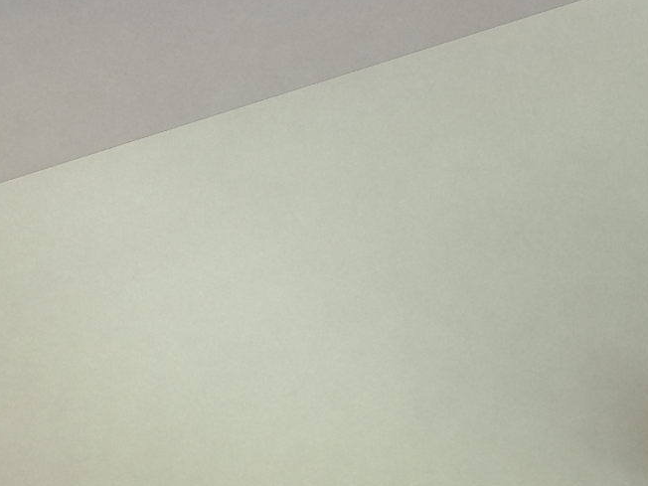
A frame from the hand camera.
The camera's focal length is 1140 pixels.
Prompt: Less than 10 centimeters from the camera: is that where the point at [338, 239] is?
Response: Nope

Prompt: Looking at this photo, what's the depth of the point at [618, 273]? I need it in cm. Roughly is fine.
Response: 23 centimeters

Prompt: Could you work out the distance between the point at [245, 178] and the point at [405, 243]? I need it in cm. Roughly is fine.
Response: 5 centimeters

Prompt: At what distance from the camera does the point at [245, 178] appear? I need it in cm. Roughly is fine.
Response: 27 centimeters

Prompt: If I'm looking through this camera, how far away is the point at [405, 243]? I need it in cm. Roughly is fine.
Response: 24 centimeters

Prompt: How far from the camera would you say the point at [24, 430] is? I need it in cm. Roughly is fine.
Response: 20 centimeters

